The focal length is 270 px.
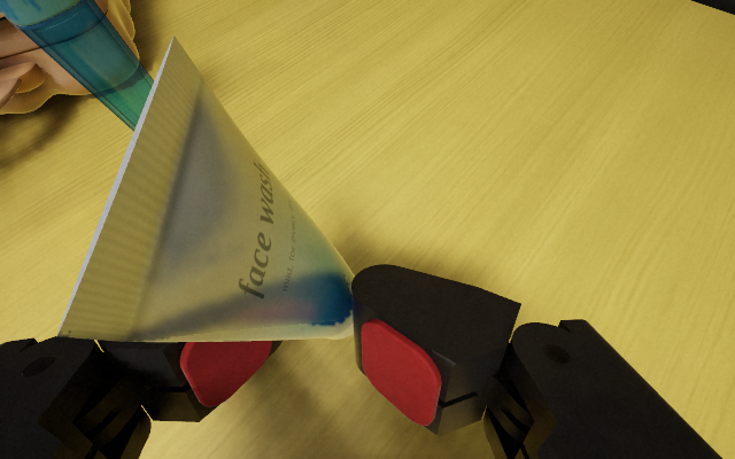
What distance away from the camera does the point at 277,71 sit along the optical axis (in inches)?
10.87

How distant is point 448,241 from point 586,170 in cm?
13.2

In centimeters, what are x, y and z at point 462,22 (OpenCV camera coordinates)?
(10.5, -23.0, 30.4)

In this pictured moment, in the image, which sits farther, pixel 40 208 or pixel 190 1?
pixel 190 1

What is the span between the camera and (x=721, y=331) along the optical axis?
0.169m

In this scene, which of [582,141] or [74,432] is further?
[582,141]

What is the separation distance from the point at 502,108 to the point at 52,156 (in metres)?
0.397

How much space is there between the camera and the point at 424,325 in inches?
3.26

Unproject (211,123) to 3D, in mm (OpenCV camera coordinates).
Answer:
(-30, -21, 53)

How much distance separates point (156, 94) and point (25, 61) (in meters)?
0.320

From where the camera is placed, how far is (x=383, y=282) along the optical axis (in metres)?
0.100

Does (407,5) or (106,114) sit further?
(407,5)

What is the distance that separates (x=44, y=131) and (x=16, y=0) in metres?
0.173

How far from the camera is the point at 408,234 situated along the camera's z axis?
0.655 ft

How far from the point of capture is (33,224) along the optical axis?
20.9 cm

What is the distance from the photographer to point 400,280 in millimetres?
101

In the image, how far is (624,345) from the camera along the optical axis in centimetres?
16.7
